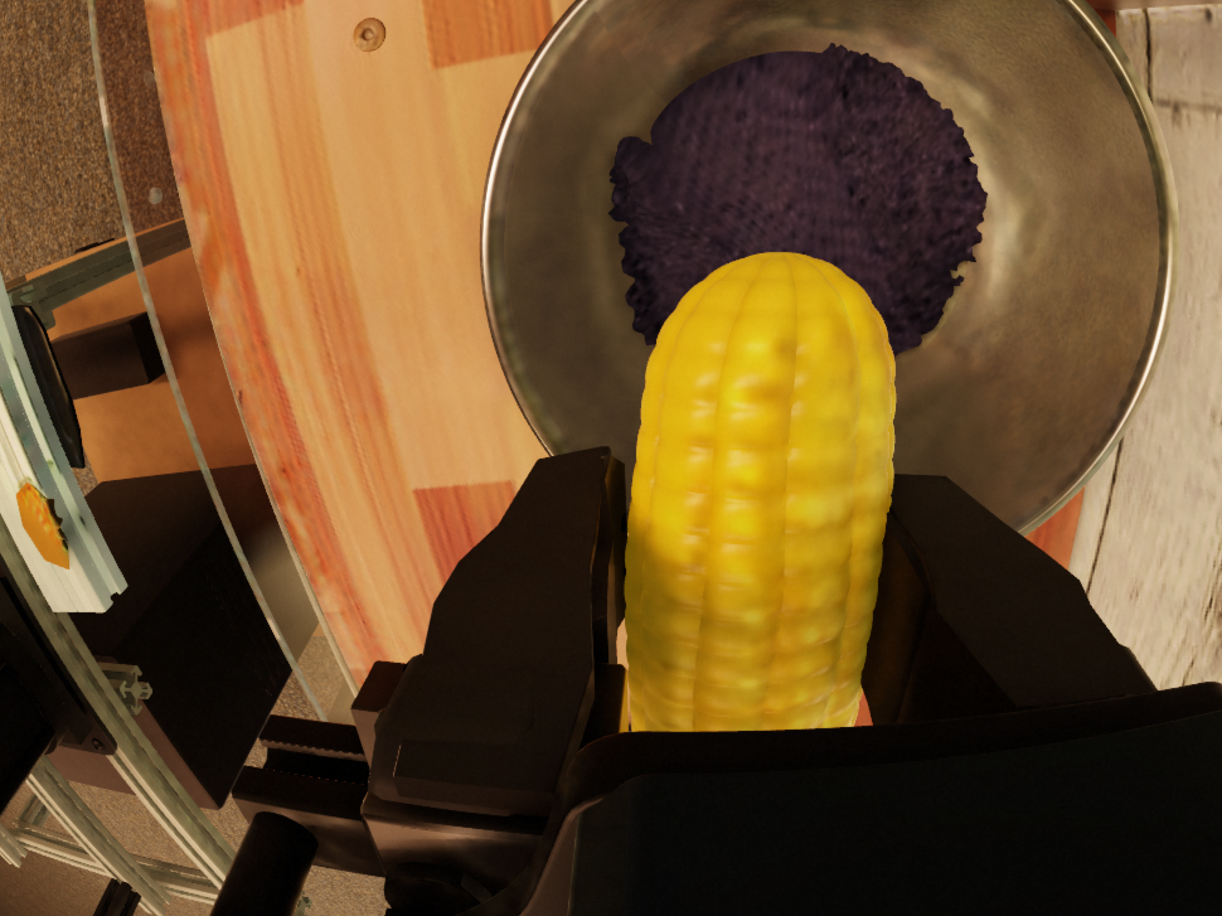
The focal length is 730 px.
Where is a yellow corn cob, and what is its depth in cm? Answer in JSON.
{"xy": [747, 436], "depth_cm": 6.6}
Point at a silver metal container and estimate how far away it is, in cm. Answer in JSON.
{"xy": [1110, 261], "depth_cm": 11.8}
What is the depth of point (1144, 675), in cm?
5.1
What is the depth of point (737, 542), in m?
0.069
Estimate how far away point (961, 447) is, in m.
0.144
